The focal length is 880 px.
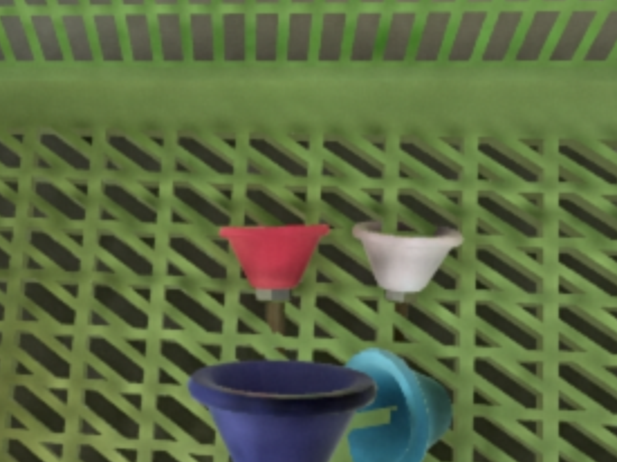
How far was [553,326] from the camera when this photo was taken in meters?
0.19

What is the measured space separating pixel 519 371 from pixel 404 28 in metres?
0.09

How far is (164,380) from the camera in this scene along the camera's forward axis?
0.20 m

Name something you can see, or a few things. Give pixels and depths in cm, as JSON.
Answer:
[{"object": "red flared cone", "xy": [274, 261], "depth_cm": 18.1}, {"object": "blue flared cup", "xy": [418, 422], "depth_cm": 16.5}, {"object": "blue flared cone", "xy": [297, 438], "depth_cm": 9.5}, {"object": "white flared cone", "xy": [404, 276], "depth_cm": 18.5}]

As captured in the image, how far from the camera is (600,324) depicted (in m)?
0.19

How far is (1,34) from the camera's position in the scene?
0.606ft

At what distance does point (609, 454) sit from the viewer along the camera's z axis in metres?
0.20

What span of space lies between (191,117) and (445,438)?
0.287ft

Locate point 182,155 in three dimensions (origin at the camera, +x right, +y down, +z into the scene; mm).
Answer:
(-28, -17, 196)

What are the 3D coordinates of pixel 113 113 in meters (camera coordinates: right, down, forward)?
(-0.045, -0.027, 0.198)

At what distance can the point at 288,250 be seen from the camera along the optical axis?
0.18 meters

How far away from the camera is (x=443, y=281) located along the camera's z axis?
207mm

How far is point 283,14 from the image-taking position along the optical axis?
183mm
